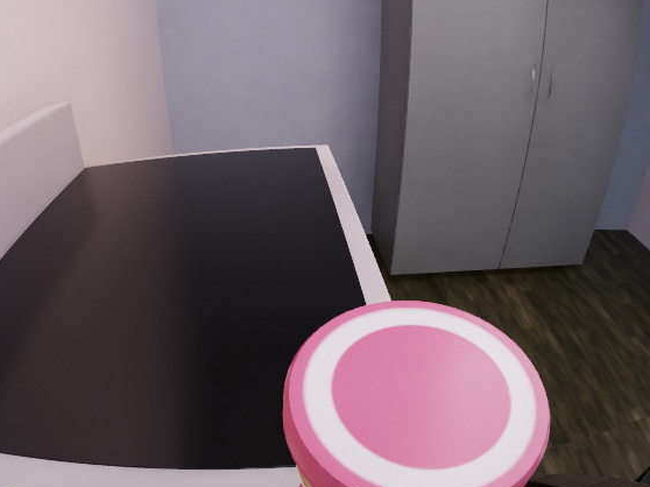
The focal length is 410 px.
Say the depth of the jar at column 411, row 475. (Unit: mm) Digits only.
88
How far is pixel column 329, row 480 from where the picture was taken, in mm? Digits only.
87
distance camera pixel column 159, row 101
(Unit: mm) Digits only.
1718
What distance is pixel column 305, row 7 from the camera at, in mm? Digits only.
1712
